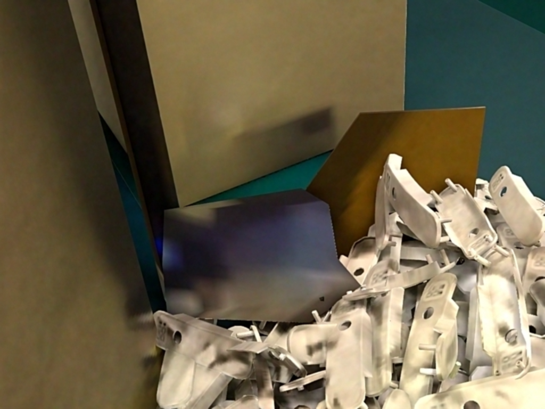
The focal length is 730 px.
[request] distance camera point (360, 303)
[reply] around 45.9 centimeters
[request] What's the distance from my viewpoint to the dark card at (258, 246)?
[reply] around 50.7 centimeters
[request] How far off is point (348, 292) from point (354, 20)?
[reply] around 33.9 centimeters
